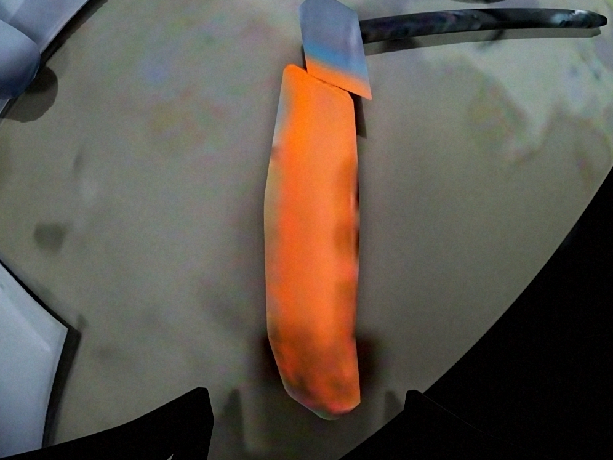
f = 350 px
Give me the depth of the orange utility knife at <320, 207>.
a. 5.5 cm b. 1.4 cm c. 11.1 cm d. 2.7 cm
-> c.
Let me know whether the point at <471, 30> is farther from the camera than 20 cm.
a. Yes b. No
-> b.
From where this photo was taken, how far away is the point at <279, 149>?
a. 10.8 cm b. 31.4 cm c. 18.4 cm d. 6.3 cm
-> a.
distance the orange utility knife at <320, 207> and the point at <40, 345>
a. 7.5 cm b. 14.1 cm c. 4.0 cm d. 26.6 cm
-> b.
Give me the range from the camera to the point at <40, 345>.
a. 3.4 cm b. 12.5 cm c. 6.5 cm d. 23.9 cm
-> b.
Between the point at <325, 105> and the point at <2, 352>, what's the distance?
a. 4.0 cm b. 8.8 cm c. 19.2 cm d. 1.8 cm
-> c.
